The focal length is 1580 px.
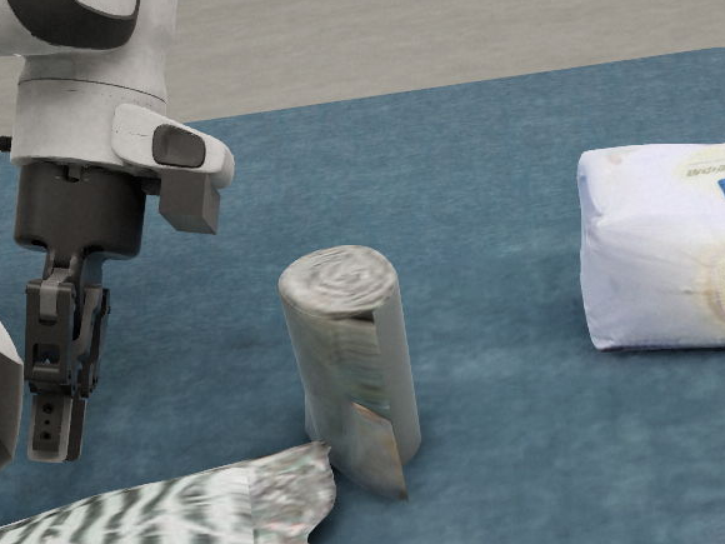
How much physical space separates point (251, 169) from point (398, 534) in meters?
0.426

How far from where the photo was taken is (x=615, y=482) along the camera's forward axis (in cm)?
91.2

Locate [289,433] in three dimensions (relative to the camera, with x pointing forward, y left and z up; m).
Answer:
(0.998, 0.046, -0.102)

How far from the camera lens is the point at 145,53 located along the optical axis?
0.945 m

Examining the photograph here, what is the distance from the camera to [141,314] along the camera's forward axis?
112.6 centimetres

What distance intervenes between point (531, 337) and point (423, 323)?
0.254 ft

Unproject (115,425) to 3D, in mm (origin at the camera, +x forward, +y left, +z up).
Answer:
(1034, 161, -100)

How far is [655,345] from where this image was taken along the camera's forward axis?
99.3 cm

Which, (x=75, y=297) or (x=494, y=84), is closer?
(x=75, y=297)

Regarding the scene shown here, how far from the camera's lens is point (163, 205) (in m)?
0.914

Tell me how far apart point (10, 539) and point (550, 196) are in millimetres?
458

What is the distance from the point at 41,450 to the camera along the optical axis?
921 mm

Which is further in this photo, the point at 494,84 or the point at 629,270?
the point at 494,84

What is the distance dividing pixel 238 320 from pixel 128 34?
0.256 m

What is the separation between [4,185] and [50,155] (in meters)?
0.393

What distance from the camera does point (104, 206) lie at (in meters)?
0.927

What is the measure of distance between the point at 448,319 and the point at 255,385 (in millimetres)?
136

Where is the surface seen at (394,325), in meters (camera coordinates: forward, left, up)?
(0.898, -0.018, -0.031)

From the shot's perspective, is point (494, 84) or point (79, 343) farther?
point (494, 84)

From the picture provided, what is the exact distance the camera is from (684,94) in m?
1.227

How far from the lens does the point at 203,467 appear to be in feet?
3.241
